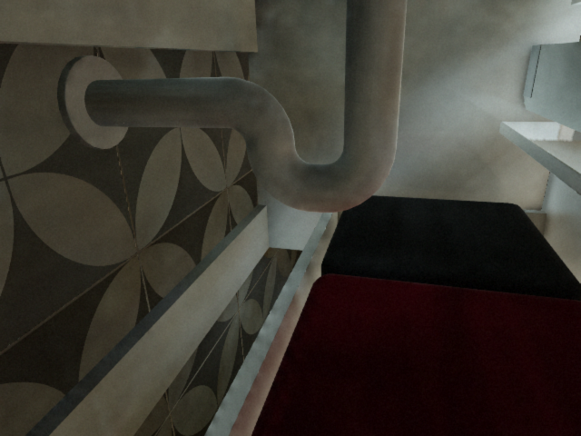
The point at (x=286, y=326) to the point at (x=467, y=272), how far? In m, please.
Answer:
0.191 metres
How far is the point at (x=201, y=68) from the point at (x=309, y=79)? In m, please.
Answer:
0.200 metres
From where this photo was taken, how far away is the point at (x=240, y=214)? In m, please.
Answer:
0.663 metres
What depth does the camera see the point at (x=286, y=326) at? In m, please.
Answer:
0.384 metres
